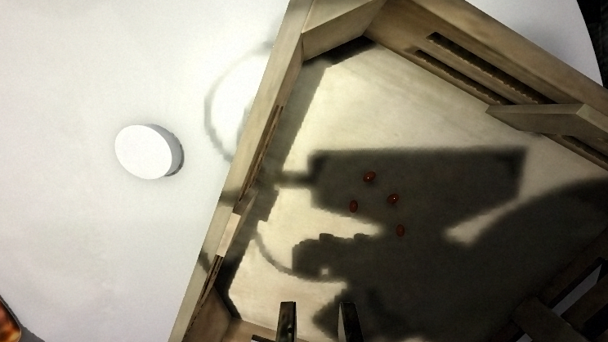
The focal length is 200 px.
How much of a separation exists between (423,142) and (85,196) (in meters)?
0.269

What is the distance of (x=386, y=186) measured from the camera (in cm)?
15.4

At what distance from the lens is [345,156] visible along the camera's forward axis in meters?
0.147

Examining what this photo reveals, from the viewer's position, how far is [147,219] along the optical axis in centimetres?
16.9

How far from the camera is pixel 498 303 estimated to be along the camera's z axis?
18.6cm

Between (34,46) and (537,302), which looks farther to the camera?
(537,302)

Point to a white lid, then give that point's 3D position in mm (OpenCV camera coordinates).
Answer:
(147,146), at (-109, -17, 140)

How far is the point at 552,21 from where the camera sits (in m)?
0.122

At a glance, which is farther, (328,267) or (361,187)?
(328,267)

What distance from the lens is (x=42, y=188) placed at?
0.163 m

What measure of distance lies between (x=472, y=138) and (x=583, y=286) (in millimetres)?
200

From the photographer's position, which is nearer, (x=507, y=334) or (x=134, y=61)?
(x=134, y=61)

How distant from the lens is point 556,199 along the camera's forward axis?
15.4 cm

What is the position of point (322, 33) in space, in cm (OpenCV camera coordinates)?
(0.9, -6.4, 9.2)

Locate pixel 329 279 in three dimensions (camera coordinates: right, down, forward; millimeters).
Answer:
(24, 100, 181)

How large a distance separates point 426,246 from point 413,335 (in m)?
0.108

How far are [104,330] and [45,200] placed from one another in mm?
149

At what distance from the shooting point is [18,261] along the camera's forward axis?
0.185 meters
